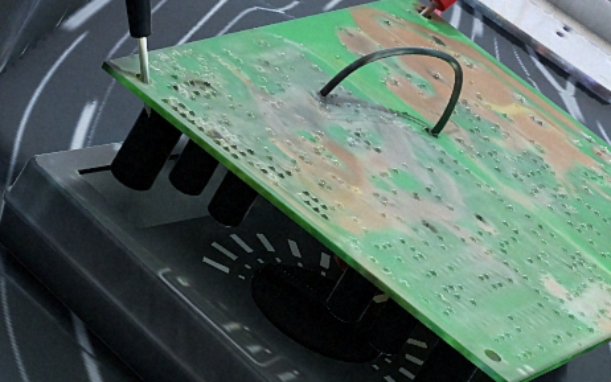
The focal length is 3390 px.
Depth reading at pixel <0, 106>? Along the camera's viewing axis, pixel <0, 106> is 778 mm out.
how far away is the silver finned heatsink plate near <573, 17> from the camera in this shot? The z-distance from the camera to the silver finned heatsink plate near <573, 17> is 974 mm.
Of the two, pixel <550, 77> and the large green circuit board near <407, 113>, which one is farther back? Checking pixel <550, 77> against the large green circuit board near <407, 113>, the farther from the camera turns out to be pixel <550, 77>.
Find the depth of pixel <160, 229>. Pixel <160, 229> lies at roughly 716 mm from the camera.
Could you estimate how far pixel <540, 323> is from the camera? Pixel <540, 323> sits 701 mm from the camera.
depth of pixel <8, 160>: The photo places pixel <8, 160> at a depth of 759 mm.
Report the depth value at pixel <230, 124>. From where the picture was taken, pixel <230, 124> is about 707 mm away.
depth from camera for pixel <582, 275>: The range from the camera to pixel <582, 275> is 734 mm.
